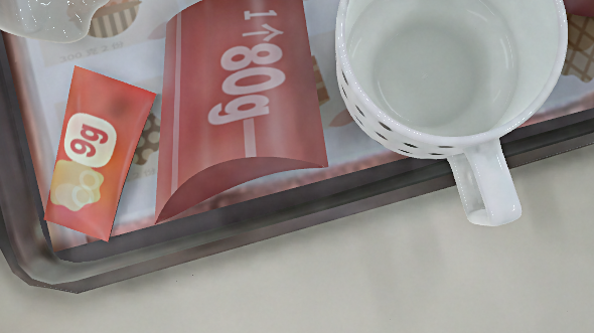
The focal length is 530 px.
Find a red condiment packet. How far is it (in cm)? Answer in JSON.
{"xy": [99, 102], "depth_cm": 28.1}
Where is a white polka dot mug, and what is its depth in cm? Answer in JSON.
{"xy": [409, 76], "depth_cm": 28.3}
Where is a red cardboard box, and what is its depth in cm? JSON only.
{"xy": [208, 113], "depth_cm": 24.0}
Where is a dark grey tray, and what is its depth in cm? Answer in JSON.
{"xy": [14, 218], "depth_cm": 27.3}
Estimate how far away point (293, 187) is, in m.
0.28
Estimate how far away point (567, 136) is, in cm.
27.4
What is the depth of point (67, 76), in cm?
29.1
